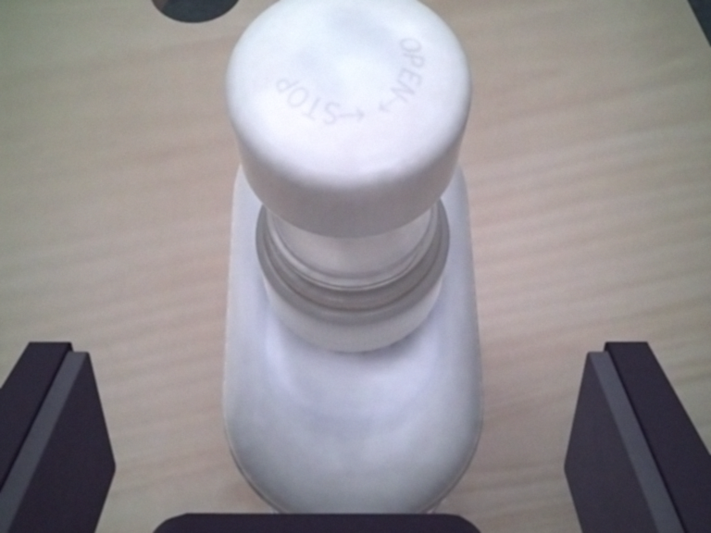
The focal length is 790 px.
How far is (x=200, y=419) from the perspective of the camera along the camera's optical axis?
327 mm

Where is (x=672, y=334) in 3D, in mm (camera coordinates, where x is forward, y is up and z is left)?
(342, -29, -137)

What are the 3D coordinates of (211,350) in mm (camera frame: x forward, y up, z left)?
(339, -36, 62)

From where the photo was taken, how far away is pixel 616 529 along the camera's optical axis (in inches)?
4.32

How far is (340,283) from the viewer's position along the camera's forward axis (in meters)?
0.13

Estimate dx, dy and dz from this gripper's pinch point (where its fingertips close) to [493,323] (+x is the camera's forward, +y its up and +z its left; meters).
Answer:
(0.213, -0.001, -0.063)

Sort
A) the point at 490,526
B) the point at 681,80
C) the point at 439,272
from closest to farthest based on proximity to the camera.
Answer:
the point at 439,272, the point at 490,526, the point at 681,80

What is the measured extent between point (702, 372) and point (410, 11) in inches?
11.11

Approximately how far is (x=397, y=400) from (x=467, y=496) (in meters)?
0.18

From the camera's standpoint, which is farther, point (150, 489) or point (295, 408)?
point (150, 489)

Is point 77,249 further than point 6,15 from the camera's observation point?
No

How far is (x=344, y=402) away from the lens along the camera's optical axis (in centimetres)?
14.8

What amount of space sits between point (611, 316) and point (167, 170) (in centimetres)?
21.4

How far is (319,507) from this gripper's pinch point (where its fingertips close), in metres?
0.03

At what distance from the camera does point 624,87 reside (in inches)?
15.46

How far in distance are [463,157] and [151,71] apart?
162 mm

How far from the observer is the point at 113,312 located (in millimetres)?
346

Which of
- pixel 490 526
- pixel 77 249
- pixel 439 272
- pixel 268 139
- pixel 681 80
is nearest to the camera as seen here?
pixel 268 139

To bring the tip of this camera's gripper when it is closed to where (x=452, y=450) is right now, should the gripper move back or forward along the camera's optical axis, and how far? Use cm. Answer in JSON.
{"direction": "forward", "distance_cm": 2.1}

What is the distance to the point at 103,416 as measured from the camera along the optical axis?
13.0cm

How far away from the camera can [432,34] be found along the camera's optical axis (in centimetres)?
10.1

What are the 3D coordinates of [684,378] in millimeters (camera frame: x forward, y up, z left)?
(334, -47, -139)

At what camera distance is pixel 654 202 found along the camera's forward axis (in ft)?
1.21

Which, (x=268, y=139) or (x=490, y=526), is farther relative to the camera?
(x=490, y=526)

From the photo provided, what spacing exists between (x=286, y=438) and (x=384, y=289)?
36 mm

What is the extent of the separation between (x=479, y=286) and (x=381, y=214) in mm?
253

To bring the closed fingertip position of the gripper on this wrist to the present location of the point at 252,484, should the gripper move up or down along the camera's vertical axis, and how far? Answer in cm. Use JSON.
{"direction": "down", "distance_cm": 1.9}
